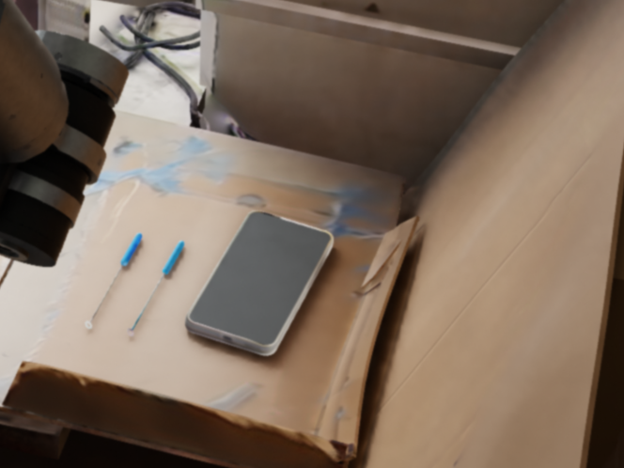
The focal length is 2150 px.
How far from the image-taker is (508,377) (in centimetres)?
140.8

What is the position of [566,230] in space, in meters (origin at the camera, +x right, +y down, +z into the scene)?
(0.174, -0.002, 1.475)

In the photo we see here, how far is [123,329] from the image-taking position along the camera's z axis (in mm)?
1740

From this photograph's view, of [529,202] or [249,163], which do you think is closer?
[529,202]

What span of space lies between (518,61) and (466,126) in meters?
0.083

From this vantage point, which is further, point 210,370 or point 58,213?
point 210,370

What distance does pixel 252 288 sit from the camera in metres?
1.783

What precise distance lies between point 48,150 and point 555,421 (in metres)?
0.379

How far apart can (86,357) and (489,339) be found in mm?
370

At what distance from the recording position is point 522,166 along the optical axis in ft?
5.467

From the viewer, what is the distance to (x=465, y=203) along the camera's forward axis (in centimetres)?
177.1

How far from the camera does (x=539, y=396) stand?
1.327 metres

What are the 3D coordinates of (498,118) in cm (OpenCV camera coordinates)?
(15.6, -9.7, 180.8)

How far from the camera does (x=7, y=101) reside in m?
1.283

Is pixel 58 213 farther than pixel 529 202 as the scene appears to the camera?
No

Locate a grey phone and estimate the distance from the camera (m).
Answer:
[242,297], 1.772 m

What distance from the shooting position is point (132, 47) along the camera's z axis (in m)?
2.037

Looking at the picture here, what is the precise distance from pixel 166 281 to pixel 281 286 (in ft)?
0.315
